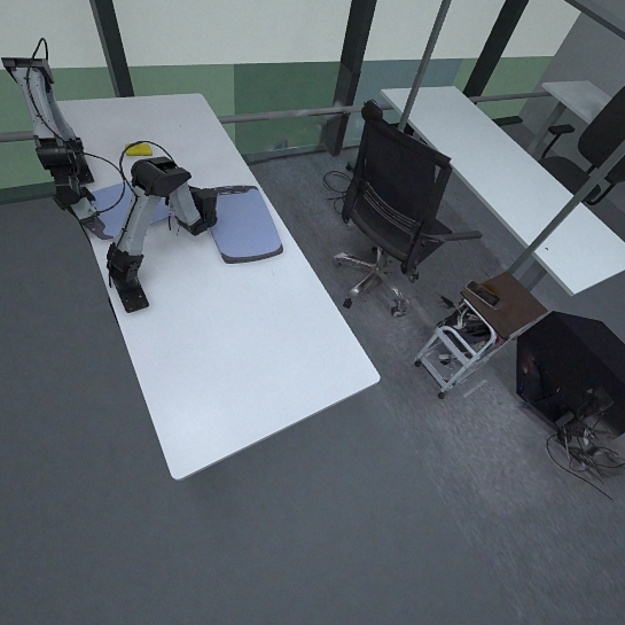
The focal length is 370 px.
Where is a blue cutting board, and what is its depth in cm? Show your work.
Position in the image: (241, 226)
Edges: (212, 231), (269, 212)
Size in pixels = √((269 − 212)² + (231 − 212)²) = 60 px
Physical size ≈ 24.3 cm
Distance = focal length × physical size / size in pixels = 370 × 24.3 / 60 = 149.8 cm
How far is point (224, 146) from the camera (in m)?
1.681
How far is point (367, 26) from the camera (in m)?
2.382
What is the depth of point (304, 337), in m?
1.250
